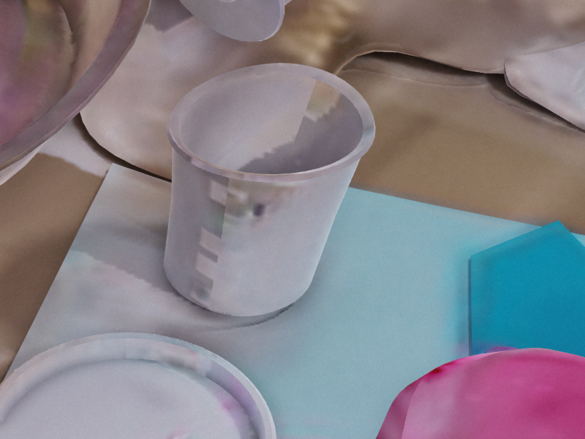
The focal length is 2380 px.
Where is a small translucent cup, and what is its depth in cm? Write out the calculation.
Pixel: (237, 150)
Opposite edges: (194, 303), (299, 64)
Apparent size = √((299 − 194)² + (303 − 64)²) = 261 px
Real size ≈ 6.5 cm
Depth = focal length × real size / apparent size = 2380 × 6.5 / 261 = 59.3 cm
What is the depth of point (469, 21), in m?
0.68
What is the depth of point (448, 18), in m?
0.68
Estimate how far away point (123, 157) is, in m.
0.64
